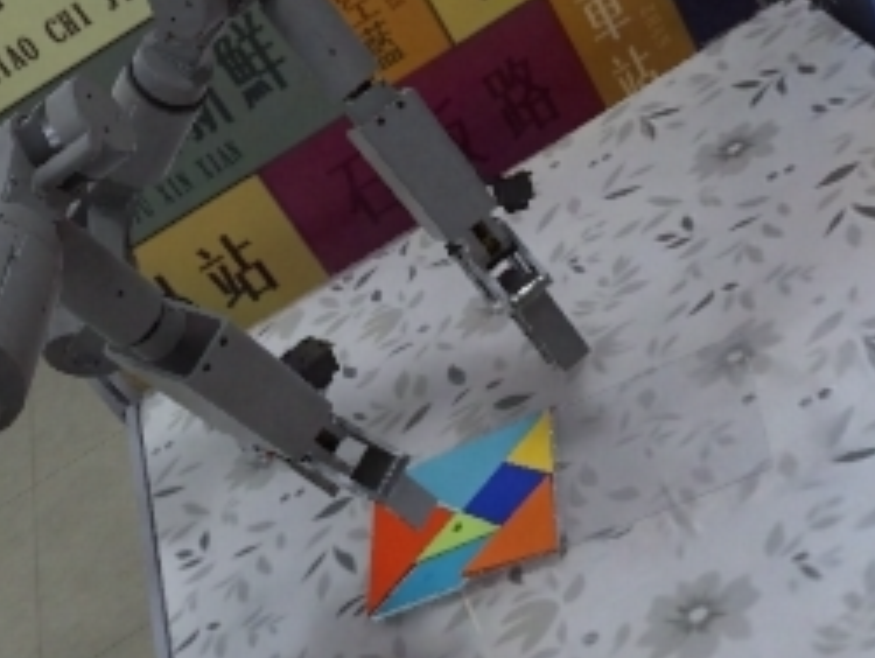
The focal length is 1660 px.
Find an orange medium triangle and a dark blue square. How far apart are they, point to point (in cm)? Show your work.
Orange medium triangle: at (523, 544), depth ~ 108.8 cm
Dark blue square: at (505, 498), depth ~ 113.4 cm
Offset across the image ~ 3.1 cm
Depth offset = 113.4 - 108.8 = 4.6 cm
Distance = sqrt(offset across the image**2 + depth offset**2) = sqrt(3.1**2 + 4.6**2) = 5.5 cm
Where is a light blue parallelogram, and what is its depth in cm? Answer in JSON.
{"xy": [421, 579], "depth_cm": 111.7}
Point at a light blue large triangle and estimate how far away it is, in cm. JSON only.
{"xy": [456, 488], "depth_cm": 116.9}
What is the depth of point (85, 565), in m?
2.83
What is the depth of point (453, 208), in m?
1.07
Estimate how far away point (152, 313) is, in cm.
89.8
